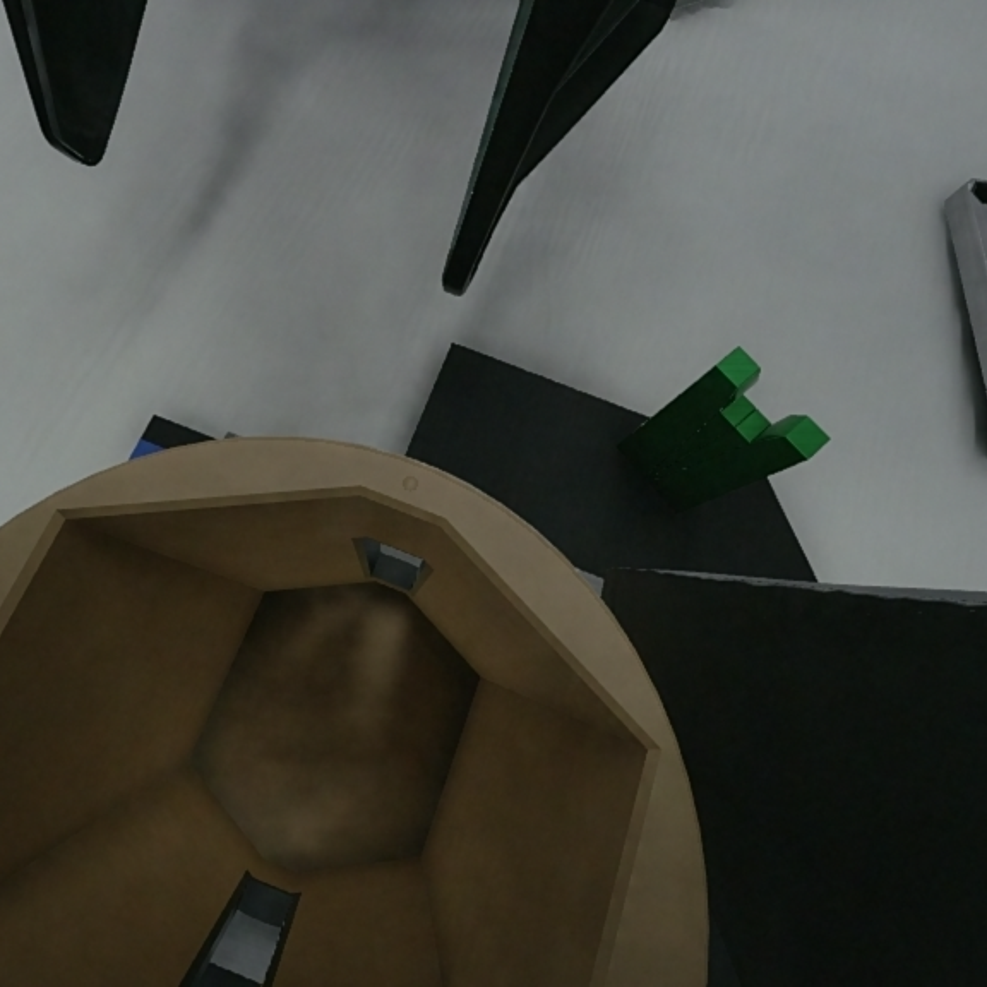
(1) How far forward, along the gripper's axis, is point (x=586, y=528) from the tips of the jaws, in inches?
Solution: 1.9 in or so.
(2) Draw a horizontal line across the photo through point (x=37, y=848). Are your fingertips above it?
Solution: Yes.
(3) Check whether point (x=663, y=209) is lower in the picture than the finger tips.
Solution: No.
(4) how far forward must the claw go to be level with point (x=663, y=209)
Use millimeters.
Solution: I'd say 144 mm.
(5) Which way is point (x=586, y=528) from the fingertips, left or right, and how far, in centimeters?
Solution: 5.3 cm to the right to line up with point (x=586, y=528).
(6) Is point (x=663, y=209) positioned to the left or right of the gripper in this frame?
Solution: Right, I think.
